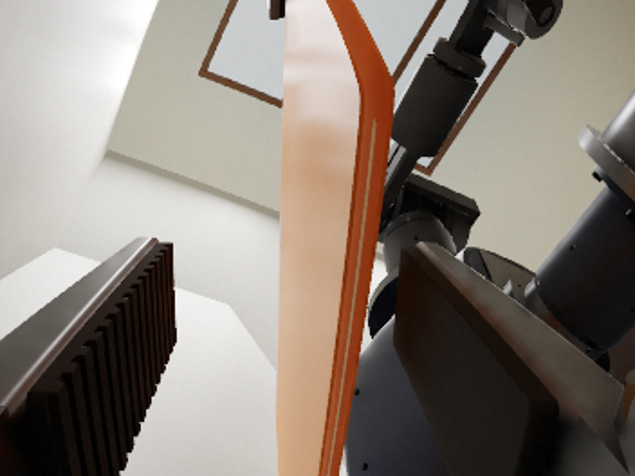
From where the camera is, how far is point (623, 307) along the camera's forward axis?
419 millimetres

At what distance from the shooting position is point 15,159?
4.950 ft

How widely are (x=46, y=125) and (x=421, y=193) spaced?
1424 millimetres

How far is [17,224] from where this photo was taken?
1821mm

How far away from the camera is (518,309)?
0.072m

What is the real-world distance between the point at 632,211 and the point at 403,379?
0.855ft

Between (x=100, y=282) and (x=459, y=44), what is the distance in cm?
70.7

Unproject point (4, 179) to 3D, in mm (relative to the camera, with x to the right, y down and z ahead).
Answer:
(-866, -195, 1459)

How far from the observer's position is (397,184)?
31.71 inches

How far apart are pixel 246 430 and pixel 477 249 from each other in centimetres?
93.1

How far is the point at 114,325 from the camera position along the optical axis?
0.219 feet

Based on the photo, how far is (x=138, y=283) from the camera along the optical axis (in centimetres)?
7.9

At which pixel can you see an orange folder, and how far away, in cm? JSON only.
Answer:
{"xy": [365, 154], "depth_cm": 9.4}

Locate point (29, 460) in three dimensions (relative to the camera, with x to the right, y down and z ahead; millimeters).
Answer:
(-26, 19, 45)

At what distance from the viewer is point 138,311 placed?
80mm
